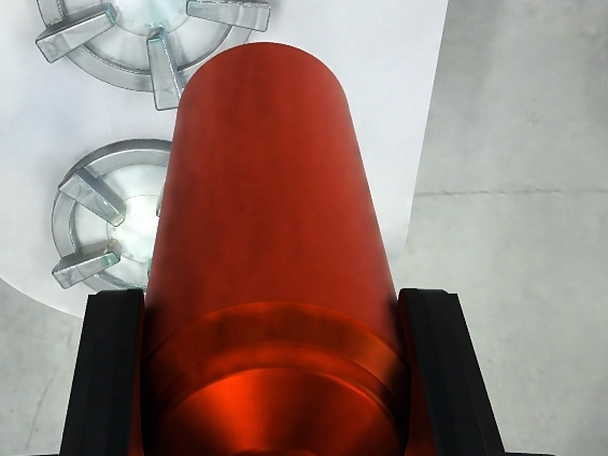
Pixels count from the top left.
From the camera, how far is the red sauce bottle at column 265, row 288 (cm)? Round it.
12 cm.
Give me the range from the camera to pixel column 553, row 111. (Unit: cm) Round it.
118 cm.
i need the depth for pixel column 5, row 330
(Unit: cm) Round it.
133 cm.
Compute the depth of pixel column 566, row 167 in camera coordinates. (Unit: cm) Round it.
122 cm.
